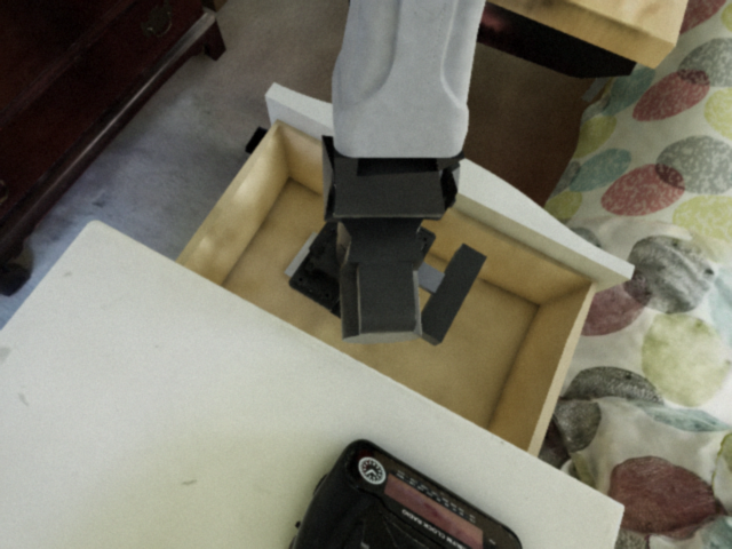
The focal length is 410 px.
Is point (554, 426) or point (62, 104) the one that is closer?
point (554, 426)

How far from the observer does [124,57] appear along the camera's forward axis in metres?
0.948

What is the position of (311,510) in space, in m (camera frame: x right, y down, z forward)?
(-0.033, 0.142, 0.249)

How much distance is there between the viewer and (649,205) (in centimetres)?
70.4

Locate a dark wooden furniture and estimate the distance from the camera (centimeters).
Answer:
[38, 121], 84.1 centimeters

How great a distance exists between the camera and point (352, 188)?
22.8 cm

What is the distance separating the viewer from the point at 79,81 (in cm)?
87.9

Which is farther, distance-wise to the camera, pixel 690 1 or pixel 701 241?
pixel 690 1

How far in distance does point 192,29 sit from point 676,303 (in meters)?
1.245

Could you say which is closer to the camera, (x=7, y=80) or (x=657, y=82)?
(x=7, y=80)

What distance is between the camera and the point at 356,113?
18.3 centimetres

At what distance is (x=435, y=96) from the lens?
0.178m

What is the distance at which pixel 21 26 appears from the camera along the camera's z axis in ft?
2.393

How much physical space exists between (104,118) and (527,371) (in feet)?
3.498

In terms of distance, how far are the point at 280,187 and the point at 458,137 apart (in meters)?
0.378

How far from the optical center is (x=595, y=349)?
0.644 meters

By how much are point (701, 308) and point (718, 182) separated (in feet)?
0.712

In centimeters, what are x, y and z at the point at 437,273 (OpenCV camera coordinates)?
(6.3, -0.1, 36.5)
